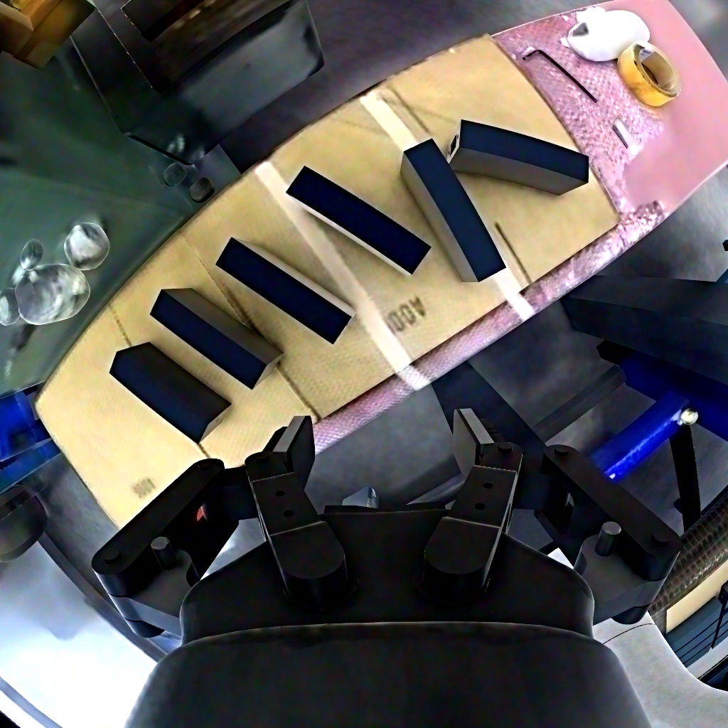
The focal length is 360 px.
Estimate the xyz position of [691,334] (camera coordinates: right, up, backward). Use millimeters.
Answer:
(641, 58, -492)

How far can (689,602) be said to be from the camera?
386 mm

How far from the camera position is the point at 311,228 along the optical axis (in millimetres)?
410

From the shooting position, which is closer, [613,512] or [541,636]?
[541,636]

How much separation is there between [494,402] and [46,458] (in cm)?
162.6

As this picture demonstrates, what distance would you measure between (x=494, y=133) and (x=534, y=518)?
18.52 inches

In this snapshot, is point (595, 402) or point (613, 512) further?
point (595, 402)

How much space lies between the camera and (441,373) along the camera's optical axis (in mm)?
451

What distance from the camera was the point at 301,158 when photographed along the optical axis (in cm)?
39.0

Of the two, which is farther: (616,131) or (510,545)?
(616,131)

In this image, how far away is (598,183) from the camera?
37.3cm

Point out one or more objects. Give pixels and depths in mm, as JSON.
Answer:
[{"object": "dark blue box", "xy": [291, 296], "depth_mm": 353}, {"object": "yellow tape roll", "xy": [634, 83], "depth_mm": 312}]

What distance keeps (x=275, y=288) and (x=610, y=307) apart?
847 mm

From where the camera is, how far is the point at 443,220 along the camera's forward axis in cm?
33.5

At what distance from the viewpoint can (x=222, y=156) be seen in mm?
930

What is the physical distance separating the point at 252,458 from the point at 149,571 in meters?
0.052

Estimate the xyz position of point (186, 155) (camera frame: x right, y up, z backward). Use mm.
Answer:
(-320, 376, -514)

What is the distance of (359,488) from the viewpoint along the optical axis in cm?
127.8
